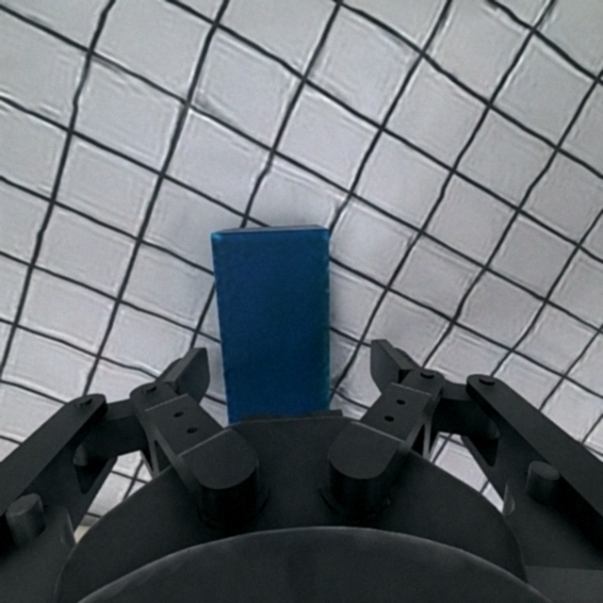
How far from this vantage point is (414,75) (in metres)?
0.145

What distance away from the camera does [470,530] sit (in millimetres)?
50

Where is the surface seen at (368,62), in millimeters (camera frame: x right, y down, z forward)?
(34, -121, 140)

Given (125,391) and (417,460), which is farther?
(125,391)

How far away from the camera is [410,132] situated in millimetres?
152

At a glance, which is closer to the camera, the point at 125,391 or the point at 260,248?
the point at 260,248

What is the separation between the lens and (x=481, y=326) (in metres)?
0.176

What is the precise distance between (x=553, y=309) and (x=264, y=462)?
205 mm

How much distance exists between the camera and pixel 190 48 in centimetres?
13.3

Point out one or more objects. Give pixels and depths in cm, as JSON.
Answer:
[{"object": "dark blue box", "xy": [261, 280], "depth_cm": 12.9}]

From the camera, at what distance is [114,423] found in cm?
9.1

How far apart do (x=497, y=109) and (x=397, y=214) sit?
0.254ft

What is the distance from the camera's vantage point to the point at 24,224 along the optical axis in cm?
14.9

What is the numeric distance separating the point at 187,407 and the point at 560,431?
100 millimetres

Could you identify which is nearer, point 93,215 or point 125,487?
point 93,215

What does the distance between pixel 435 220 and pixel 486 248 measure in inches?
1.47

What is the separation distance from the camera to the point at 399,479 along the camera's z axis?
61 mm

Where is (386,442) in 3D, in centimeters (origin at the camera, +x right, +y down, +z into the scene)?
(1.8, 3.1, 6.0)
